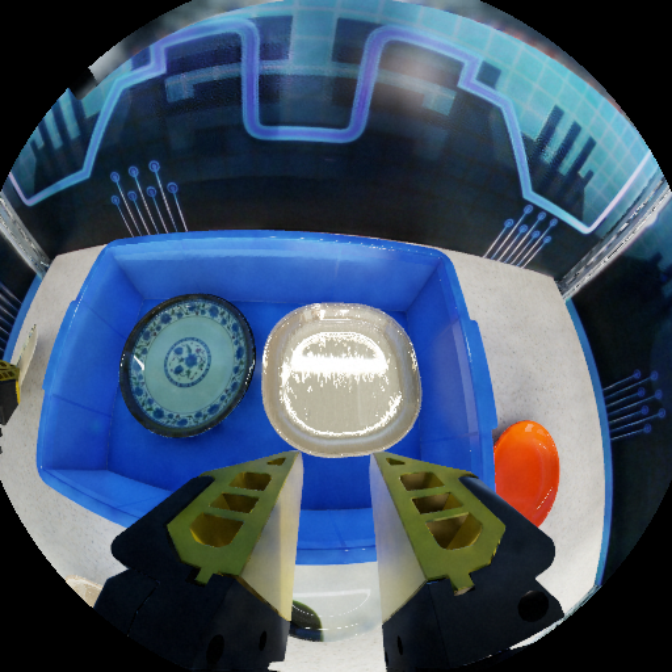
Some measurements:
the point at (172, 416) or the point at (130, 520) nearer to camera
The point at (130, 520).

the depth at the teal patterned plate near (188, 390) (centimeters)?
~20.9 centimetres.

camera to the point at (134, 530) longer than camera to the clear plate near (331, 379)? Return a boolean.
False

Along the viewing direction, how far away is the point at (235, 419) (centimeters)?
~21.4 centimetres.

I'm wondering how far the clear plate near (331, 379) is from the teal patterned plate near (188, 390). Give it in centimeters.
~13.9 centimetres.

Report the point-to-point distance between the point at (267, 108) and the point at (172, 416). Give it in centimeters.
~32.3 centimetres.

